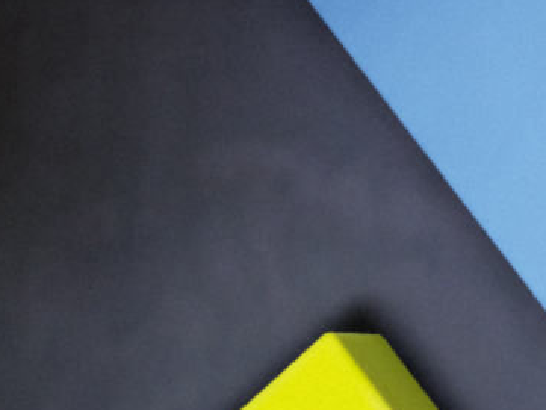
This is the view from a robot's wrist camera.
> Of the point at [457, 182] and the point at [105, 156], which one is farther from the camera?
The point at [105, 156], it's more distant.
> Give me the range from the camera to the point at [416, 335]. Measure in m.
I'd say 0.198m.
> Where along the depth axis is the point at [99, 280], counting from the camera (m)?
Its depth is about 0.216m.
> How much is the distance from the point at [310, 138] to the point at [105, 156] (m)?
About 0.027m apart.
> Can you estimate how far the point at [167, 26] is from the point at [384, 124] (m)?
The distance is about 0.030m.
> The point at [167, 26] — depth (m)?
About 0.215m from the camera.
